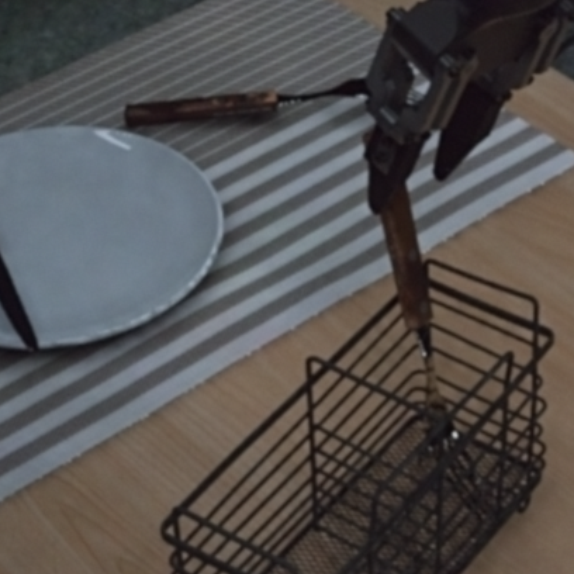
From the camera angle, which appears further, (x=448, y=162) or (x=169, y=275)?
(x=169, y=275)

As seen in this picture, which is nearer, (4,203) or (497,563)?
(497,563)

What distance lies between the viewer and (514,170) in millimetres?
1203

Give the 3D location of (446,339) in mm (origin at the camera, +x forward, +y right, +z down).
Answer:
(1093, 90, 30)

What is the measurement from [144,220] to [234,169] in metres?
0.08

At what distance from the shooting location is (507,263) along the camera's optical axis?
1.14 meters

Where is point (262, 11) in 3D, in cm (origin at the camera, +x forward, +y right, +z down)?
(134.5, -1.7, -19.1)

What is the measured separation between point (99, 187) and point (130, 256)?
0.07 meters

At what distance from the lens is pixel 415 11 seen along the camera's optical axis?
0.80 meters

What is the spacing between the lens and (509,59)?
846 mm

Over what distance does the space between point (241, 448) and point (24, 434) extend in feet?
0.73

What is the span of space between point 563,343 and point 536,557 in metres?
0.16

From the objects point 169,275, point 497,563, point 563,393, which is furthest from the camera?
point 169,275

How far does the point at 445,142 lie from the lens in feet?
2.97

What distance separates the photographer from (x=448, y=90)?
81.7 centimetres

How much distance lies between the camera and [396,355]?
3.557ft

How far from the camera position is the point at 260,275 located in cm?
113.5
